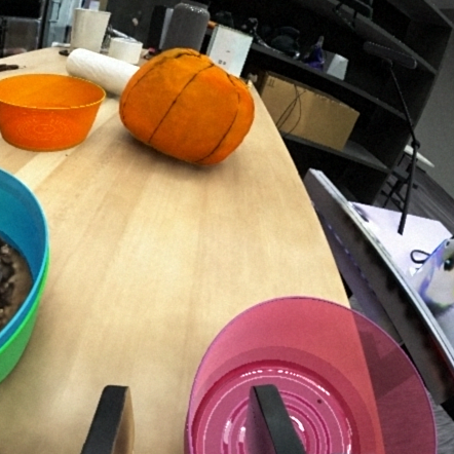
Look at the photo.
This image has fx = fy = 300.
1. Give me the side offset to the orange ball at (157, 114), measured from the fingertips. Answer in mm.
26 mm left
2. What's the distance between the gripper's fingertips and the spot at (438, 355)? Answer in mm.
Approx. 326 mm
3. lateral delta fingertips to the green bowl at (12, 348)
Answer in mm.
62 mm left
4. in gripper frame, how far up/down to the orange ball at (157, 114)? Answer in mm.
120 mm up
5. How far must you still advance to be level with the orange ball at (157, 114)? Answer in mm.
Approx. 201 mm
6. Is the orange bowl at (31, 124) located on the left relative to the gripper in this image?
Yes
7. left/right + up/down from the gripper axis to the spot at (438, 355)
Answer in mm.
273 mm right, 120 mm down
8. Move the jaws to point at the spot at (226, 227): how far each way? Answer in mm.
32 mm right, 23 mm up
